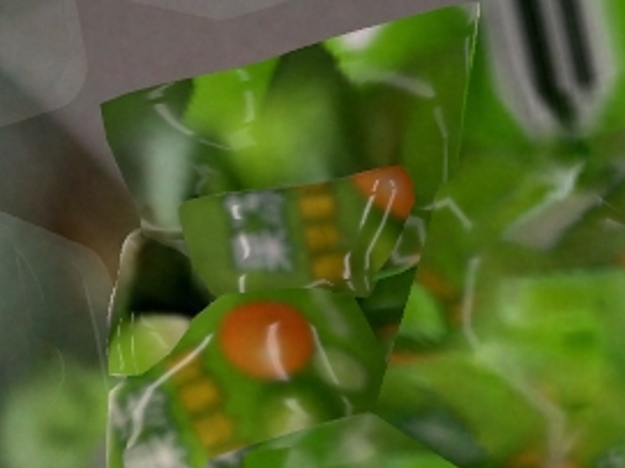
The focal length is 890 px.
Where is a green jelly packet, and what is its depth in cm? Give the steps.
Location: (358, 155)
Endpoints: (259, 62), (320, 287)
Apparent size = √((320 - 259)² + (287 - 62)²) = 233 px
Real size ≈ 5.8 cm
Distance from the camera = focal length · real size / apparent size = 890 · 5.8 / 233 = 22.2 cm
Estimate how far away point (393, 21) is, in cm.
20.7
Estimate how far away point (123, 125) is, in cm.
23.2
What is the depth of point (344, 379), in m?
0.222
